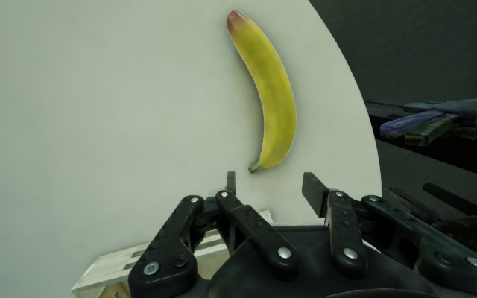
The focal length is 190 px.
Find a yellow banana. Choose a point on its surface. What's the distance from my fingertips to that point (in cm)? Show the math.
Where the fingertips would meet: pixel (268, 179), depth ≈ 17.4 cm
Yellow banana: pixel (269, 89), depth ≈ 19.5 cm
Forward = object depth - fingertip depth = 19.5 - 17.4 = 2.1 cm
Right of the fingertips ≈ 0.5 cm
Down from the fingertips ≈ -9.0 cm
Straight-line distance = sqrt(forward^2 + right^2 + down^2) = sqrt(2.1^2 + 0.5^2 + (-9.0)^2) = 9.3 cm
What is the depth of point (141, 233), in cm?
28.8
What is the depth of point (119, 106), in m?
0.23
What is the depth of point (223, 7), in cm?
20.4
